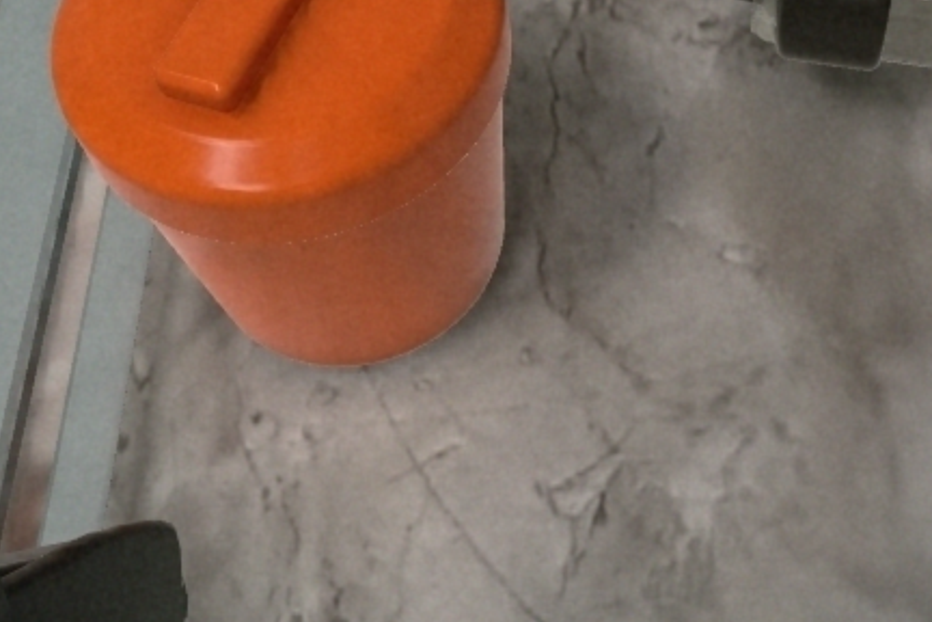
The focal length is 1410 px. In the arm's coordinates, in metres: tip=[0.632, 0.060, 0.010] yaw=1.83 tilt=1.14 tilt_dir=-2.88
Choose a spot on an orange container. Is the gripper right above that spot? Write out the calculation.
Orange container: pixel (352, 167)
Spot straight below the gripper: below the image
Offset right in the image ≈ -0.037 m
Offset up in the image ≈ 0.056 m
Image right, in the arm's axes = (cos(yaw), sin(yaw)) = (cos(1.83), sin(1.83)) = (-0.256, 0.967)
Image up, in the arm's axes = (-sin(yaw), cos(yaw)) = (-0.967, -0.256)
Move = offset right × image right + offset up × image up = -0.037 × (-0.256, 0.967) + 0.056 × (-0.967, -0.256) = (-0.045, -0.050) m
Target = tip + move = (0.632, 0.060) + (-0.045, -0.050) = (0.587, 0.010) m
Distance to move = √((-0.045)² + (-0.050)²) = 0.067 m
Lined up (within 0.02 m)? 0.067 ≥ 0.02, so no
